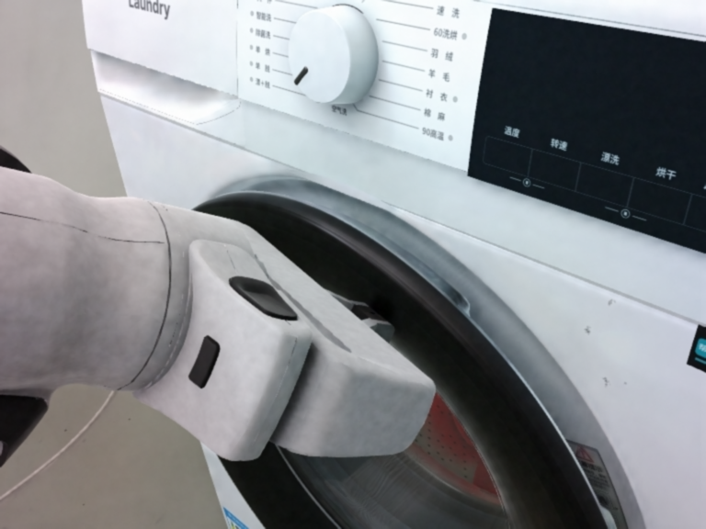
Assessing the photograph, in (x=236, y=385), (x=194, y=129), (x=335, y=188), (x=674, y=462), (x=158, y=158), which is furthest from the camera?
(x=158, y=158)

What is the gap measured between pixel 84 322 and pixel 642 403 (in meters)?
0.278

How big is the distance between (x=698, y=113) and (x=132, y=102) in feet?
1.486

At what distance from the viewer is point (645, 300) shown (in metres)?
0.356

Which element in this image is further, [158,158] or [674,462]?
[158,158]

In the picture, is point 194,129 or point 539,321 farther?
point 194,129

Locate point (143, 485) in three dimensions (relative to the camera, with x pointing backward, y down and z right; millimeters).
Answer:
(-1194, 356, -337)

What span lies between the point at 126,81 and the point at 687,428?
1.672 feet

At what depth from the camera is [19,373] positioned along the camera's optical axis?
0.283m

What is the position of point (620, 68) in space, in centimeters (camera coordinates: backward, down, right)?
(-32.6, -8.6, 11.8)

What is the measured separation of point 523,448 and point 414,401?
4.13 inches

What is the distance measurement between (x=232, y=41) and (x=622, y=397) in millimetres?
330

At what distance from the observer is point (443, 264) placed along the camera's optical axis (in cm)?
46.4

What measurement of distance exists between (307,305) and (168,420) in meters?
1.013

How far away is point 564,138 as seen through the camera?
35.2 cm

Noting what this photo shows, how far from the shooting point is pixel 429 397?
338mm

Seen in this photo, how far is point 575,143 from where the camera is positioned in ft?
1.146

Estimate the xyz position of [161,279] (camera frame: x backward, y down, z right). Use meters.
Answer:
(-0.304, 0.006, -0.079)

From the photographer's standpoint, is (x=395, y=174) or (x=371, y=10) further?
(x=395, y=174)

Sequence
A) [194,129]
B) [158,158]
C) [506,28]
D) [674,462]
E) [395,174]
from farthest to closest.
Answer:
1. [158,158]
2. [194,129]
3. [395,174]
4. [674,462]
5. [506,28]

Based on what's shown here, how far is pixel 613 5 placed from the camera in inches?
12.72

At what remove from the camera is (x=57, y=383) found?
31.5cm

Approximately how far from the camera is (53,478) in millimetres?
1222
